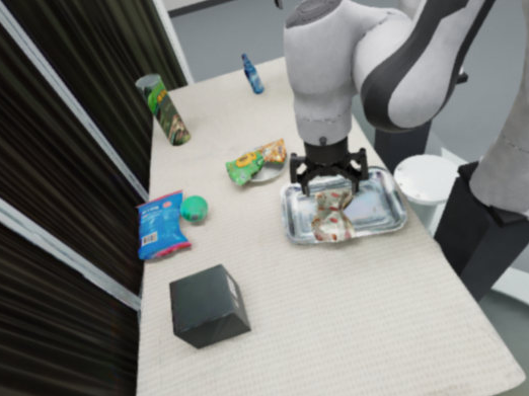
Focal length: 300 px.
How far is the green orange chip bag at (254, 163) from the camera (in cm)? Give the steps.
Real size ~ 16.9 cm
Edges: (229, 176), (285, 149)
Apparent size = sqrt((285 - 229)**2 + (176 - 149)**2) = 62 px
Depth = focal length * real size / apparent size = 300 * 16.9 / 62 = 81.8 cm
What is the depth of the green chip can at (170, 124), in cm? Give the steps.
Real size ~ 17.5 cm
Edges: (154, 92), (181, 144)
Apparent size = sqrt((181 - 154)**2 + (144 - 92)**2) = 59 px
Depth = focal length * real size / apparent size = 300 * 17.5 / 59 = 89.0 cm
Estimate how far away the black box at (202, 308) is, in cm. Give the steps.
Real size ~ 13.1 cm
Edges: (172, 319), (241, 295)
Apparent size = sqrt((241 - 172)**2 + (319 - 295)**2) = 73 px
Depth = focal length * real size / apparent size = 300 * 13.1 / 73 = 53.8 cm
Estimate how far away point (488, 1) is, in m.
0.276
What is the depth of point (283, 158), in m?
0.801
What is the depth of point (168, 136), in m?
0.944
